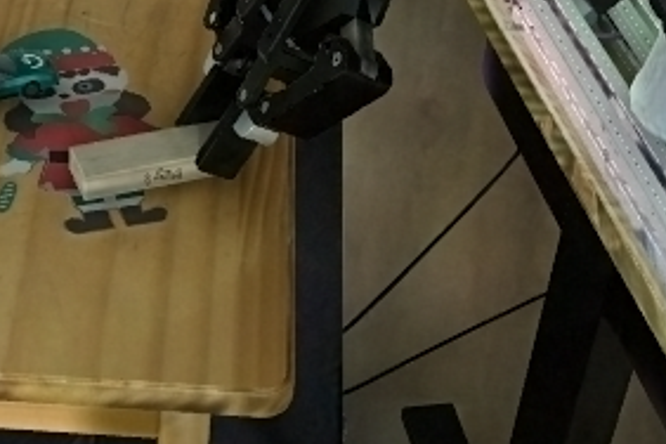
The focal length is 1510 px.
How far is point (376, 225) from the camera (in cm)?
213.5
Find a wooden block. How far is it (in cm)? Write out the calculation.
Location: (133, 159)
Opposite edges: (72, 174), (197, 151)
Size in the image = sqrt((197 - 72)^2 + (174 - 151)^2) = 127 px
Actual size: about 5.9 cm
Depth = focal length * actual size / size in the image = 1510 * 5.9 / 127 = 70.1 cm
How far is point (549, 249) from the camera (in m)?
2.109
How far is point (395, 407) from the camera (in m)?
1.864
